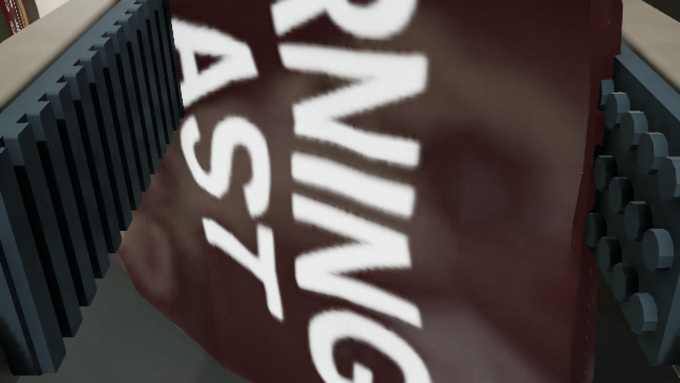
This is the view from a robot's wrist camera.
Range to the point at (138,65)? Somewhere near 0.080 meters.
Can you tell me whether the point at (225,325) or the point at (666,25) is closer to the camera? That's the point at (666,25).
distance camera the point at (200,54) It's 0.093 meters away.
Estimate depth: the point at (333,157). 0.084 meters, roughly.
For this image, determine the depth of the point at (371,278). Roughly 0.086 meters.
What's the distance between the point at (448,155) and the point at (333,157)? I'd say 0.016 meters.
